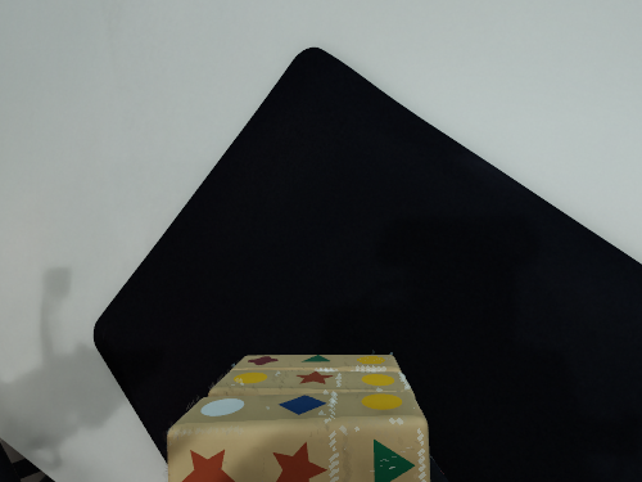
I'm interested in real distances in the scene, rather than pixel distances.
I'd like to know the distance between the spot at (x=381, y=456) and the spot at (x=293, y=275).
=> approximately 157 mm
Which is nearer in depth, the spot at (x=302, y=262) or the spot at (x=435, y=327)?
=> the spot at (x=435, y=327)
in the picture how much farther away the spot at (x=335, y=144) is than the spot at (x=607, y=478)
=> approximately 83 mm
Is the camera closer to the spot at (x=381, y=456) than to the spot at (x=293, y=275)? (yes/no)
=> yes
